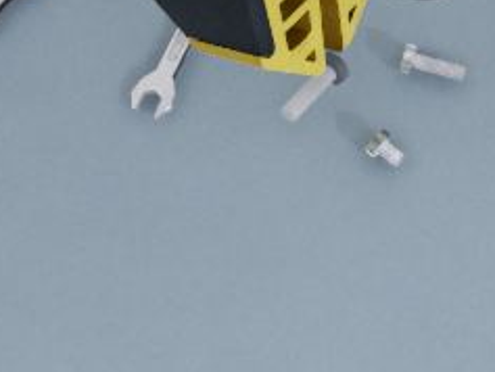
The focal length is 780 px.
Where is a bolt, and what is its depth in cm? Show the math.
Location: (339, 76)
Edge pixels: (285, 116), (342, 59)
Span in pixels = sqrt((342 - 285)^2 + (116 - 59)^2) = 81 px
True span: about 2.6 cm
Depth = focal length * true span / span in pixels = 780 * 2.6 / 81 = 25.0 cm
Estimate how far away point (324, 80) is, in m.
0.25
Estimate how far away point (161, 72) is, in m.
0.30
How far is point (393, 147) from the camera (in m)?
0.30
